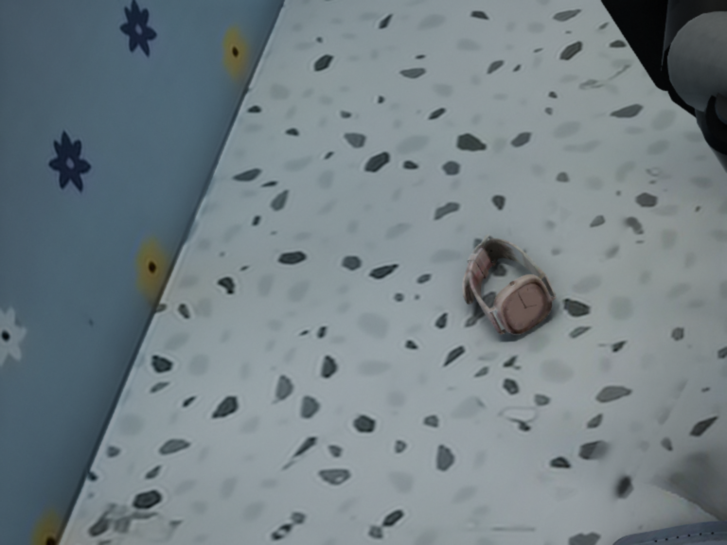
[INFO] nearest to cam (point column 420, row 46|the pink wristwatch at column 516, row 304): the pink wristwatch at column 516, row 304
[INFO] camera-nearest of point column 461, row 489 and point column 259, row 16: point column 461, row 489
[INFO] point column 297, row 122 z distance from camera: 123.5 cm
[INFO] nearer to lens (point column 305, row 449 / point column 457, row 26): point column 305, row 449
[INFO] sensor-to-point column 715, row 62 distance: 62.2 cm
